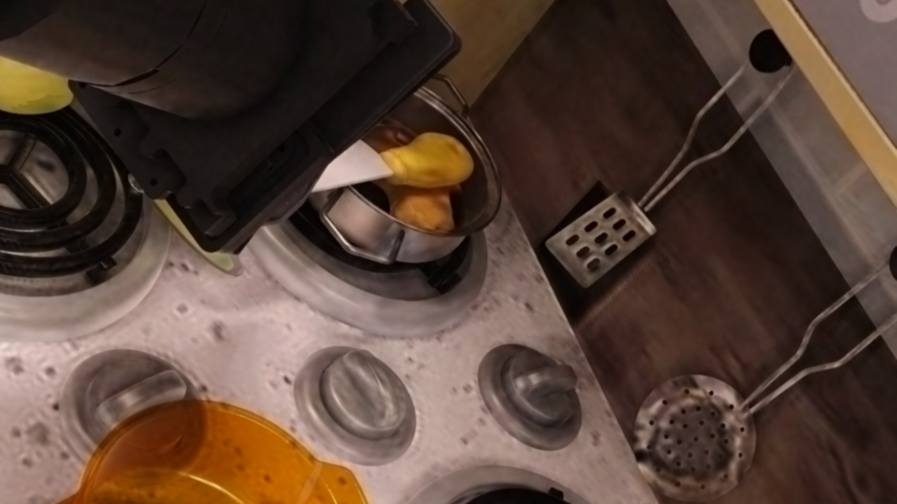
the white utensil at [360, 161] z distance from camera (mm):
496
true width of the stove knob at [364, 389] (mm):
36
